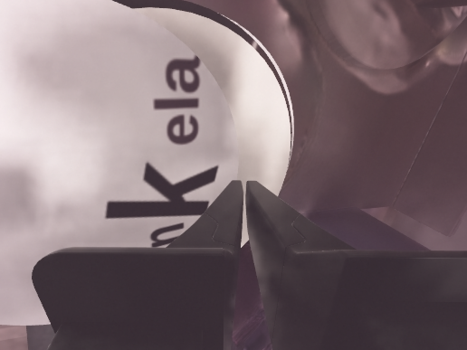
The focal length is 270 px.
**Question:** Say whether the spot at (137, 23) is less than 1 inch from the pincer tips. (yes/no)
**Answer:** no

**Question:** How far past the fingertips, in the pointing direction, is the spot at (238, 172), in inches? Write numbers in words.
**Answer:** one inch

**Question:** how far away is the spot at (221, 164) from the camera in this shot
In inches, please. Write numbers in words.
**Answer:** five inches

